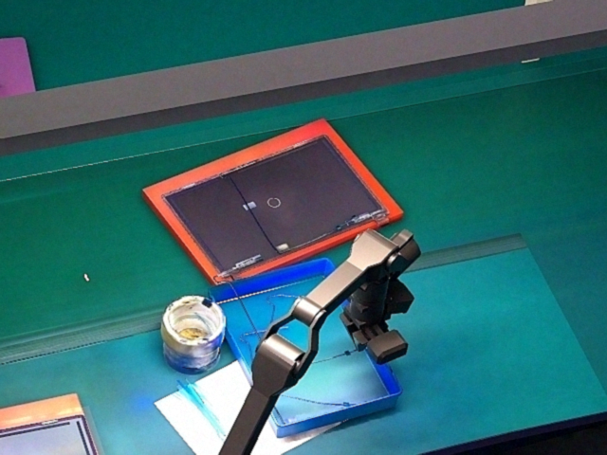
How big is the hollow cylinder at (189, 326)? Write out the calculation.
Actual size ≈ 11.2 cm
Edge pixels: (161, 326), (225, 326)
Apparent size = 225 - 161 = 64 px
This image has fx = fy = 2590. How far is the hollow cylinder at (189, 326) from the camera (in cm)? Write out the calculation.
Distance from the camera = focal length × actual size / apparent size = 2590 × 11.2 / 64 = 453.2 cm
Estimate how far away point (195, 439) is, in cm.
444.7
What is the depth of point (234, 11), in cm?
517.2
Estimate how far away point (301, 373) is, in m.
4.153
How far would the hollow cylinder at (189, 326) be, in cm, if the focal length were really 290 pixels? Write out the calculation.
Distance from the camera = focal length × actual size / apparent size = 290 × 11.2 / 64 = 50.8 cm
